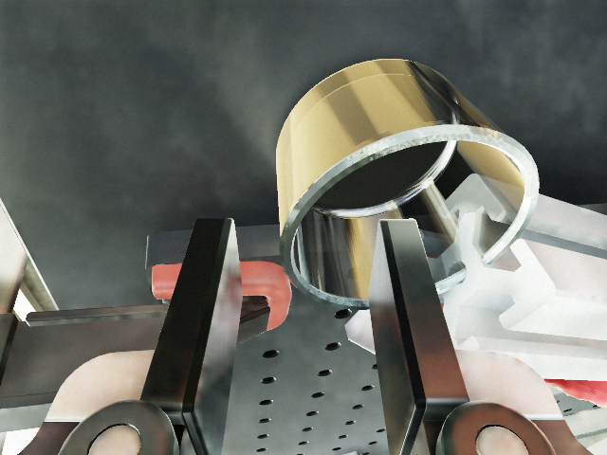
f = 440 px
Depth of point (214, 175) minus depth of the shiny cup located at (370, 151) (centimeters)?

4.2 cm

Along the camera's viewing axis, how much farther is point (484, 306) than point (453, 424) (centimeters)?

6.7 cm

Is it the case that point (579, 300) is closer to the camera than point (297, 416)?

Yes

